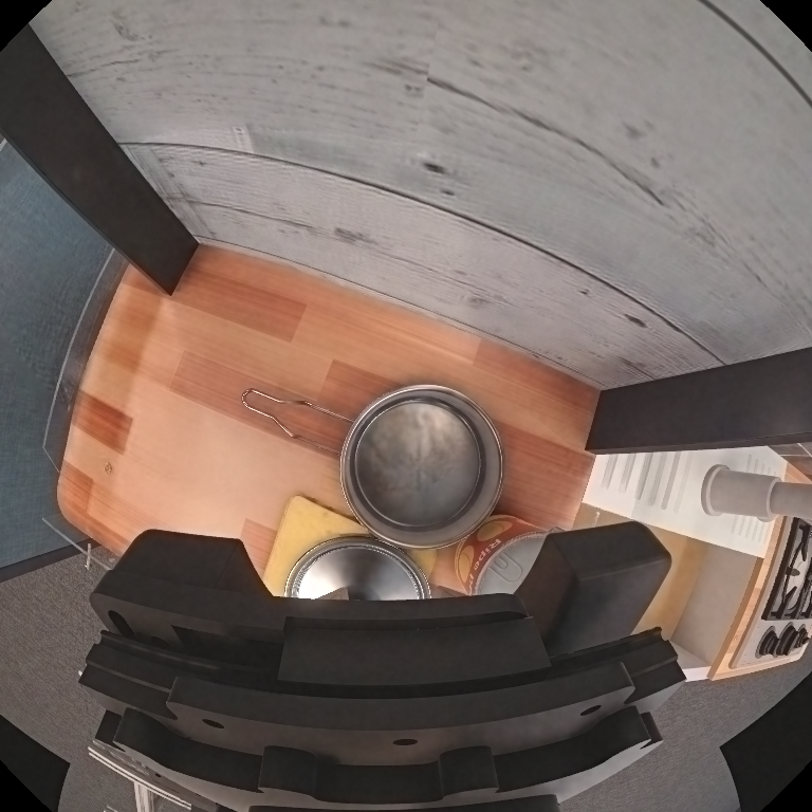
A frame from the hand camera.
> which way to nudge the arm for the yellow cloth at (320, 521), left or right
Left.
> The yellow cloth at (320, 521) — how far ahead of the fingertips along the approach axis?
2.9 inches.
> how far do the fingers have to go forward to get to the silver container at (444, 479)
3.6 inches.
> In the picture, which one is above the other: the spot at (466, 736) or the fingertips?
The fingertips.
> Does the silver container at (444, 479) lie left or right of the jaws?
Right.
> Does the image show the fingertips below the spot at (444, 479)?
Yes.
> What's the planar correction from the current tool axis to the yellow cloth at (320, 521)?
Left by 1.7 inches, then down by 0.7 inches.
